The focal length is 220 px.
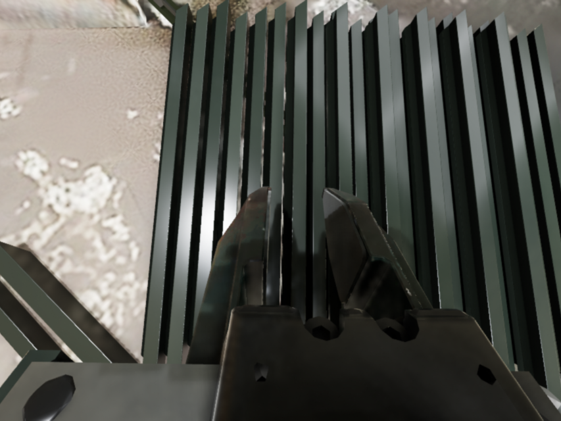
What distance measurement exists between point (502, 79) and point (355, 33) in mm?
100

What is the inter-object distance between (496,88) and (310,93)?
124mm

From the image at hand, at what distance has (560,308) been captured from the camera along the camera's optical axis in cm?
13.3

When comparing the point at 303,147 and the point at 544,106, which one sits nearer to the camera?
the point at 303,147

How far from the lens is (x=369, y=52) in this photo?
0.150 meters

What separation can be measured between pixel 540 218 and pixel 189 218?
0.736 ft

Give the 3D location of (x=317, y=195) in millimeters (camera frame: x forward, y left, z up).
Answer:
(138, -23, 9)

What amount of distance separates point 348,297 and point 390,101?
125 mm

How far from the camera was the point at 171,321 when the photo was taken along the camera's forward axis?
0.123 m

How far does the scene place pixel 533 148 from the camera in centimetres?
14.9

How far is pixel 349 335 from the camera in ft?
0.093

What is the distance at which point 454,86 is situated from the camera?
0.487ft

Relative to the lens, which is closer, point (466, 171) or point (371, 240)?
point (371, 240)

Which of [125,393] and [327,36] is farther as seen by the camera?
[327,36]

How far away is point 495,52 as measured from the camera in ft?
0.489

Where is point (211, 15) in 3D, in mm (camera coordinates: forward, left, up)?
(162, 51, 143)

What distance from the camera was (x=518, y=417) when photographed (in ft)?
0.075
